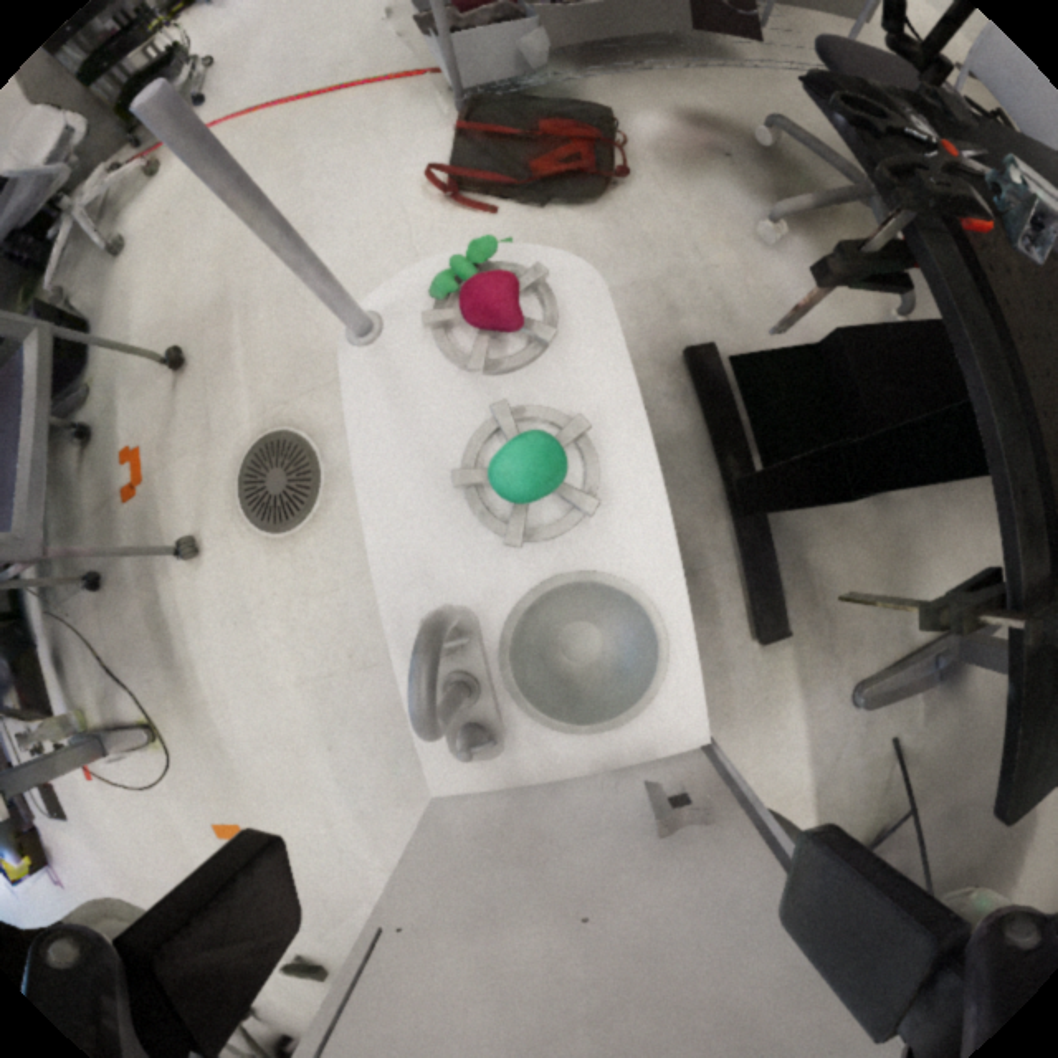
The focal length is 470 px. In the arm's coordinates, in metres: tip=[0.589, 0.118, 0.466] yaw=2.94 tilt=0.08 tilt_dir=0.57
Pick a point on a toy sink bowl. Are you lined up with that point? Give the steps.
Toy sink bowl: at (551, 647)
Where the gripper would land: (554, 597)
Error right in the image ~ -0.003 m
Error up in the image ~ -0.058 m
Image right, in the arm's axes = (cos(yaw), sin(yaw)) = (cos(2.94), sin(2.94)) = (-0.980, 0.200)
Image up, in the arm's axes = (-sin(yaw), cos(yaw)) = (-0.200, -0.980)
Move = error right * image right + error up * image up = -0.003 * (-0.980, 0.200) + (-0.058) * (-0.200, -0.980) = (0.015, 0.056) m
New position = tip + move = (0.589, 0.118) + (0.015, 0.056) = (0.604, 0.174) m
Distance to move = sqrt(0.015**2 + 0.056**2) = 0.058 m
Lined up (within 0.02 m)? 0.058 >= 0.02, so no
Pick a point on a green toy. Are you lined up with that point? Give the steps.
Green toy: at (529, 460)
Where the gripper would land: (554, 597)
Error right in the image ~ -0.019 m
Error up in the image ~ 0.122 m
Image right, in the arm's axes = (cos(yaw), sin(yaw)) = (cos(2.94), sin(2.94)) = (-0.980, 0.200)
Image up, in the arm's axes = (-sin(yaw), cos(yaw)) = (-0.200, -0.980)
Move = error right * image right + error up * image up = -0.019 * (-0.980, 0.200) + 0.122 * (-0.200, -0.980) = (-0.006, -0.123) m
New position = tip + move = (0.589, 0.118) + (-0.006, -0.123) = (0.583, -0.005) m
Distance to move = sqrt((-0.006)**2 + (-0.123)**2) = 0.123 m
Lined up (within 0.02 m)? 0.123 >= 0.02, so no
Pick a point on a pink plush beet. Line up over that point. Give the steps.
Pink plush beet: at (483, 309)
Where the gripper would land: (554, 597)
Error right in the image ~ -0.063 m
Error up in the image ~ 0.269 m
Image right, in the arm's axes = (cos(yaw), sin(yaw)) = (cos(2.94), sin(2.94)) = (-0.980, 0.200)
Image up, in the arm's axes = (-sin(yaw), cos(yaw)) = (-0.200, -0.980)
Move = error right * image right + error up * image up = -0.063 * (-0.980, 0.200) + 0.269 * (-0.200, -0.980) = (0.008, -0.276) m
New position = tip + move = (0.589, 0.118) + (0.008, -0.276) = (0.597, -0.158) m
Distance to move = sqrt(0.008**2 + (-0.276)**2) = 0.276 m
Already lined up (within 0.02 m)? 0.276 >= 0.02, so no
